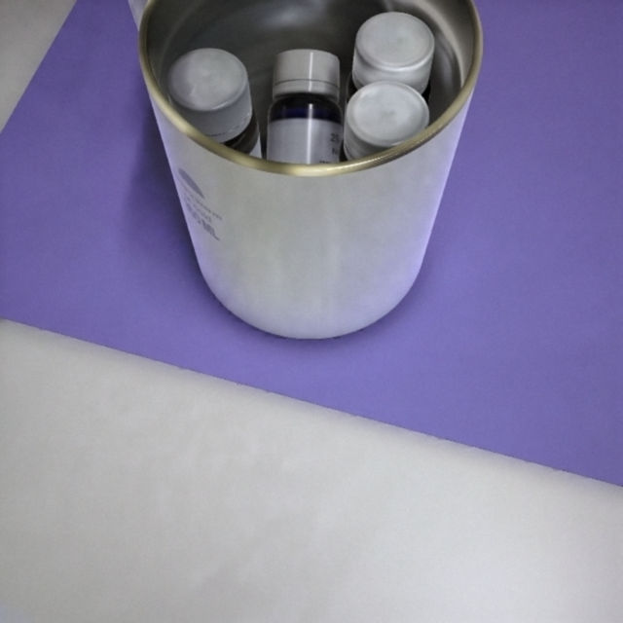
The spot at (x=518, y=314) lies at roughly 25.2 cm from the camera.
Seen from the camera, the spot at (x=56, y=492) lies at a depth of 22.9 cm.
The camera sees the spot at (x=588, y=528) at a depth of 22.4 cm.
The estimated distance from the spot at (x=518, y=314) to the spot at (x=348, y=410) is 7.0 cm.
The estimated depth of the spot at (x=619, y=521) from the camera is 22.5 cm.
